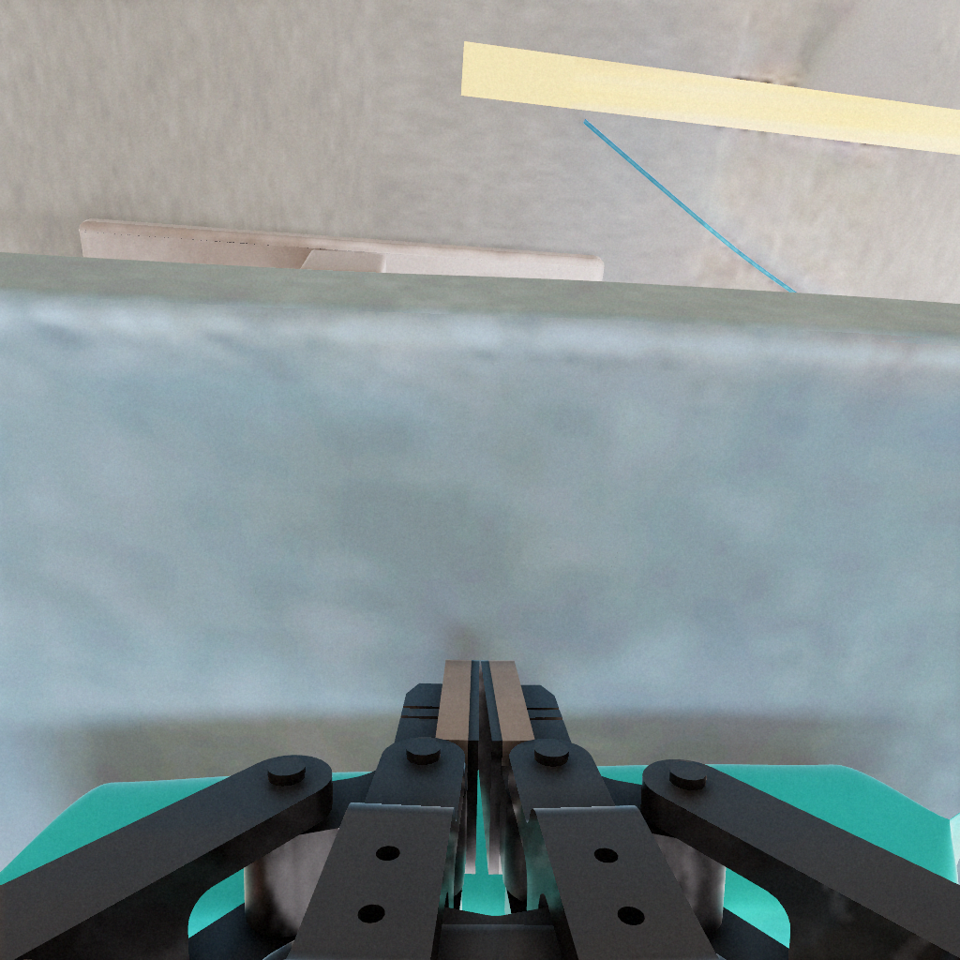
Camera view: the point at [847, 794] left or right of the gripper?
Right.
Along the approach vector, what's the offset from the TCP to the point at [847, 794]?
Roughly 0.009 m.
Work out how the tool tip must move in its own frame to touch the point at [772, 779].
0.063 m to the right, 0.020 m down, 0.013 m forward.
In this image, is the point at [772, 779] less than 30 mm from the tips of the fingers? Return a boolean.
False
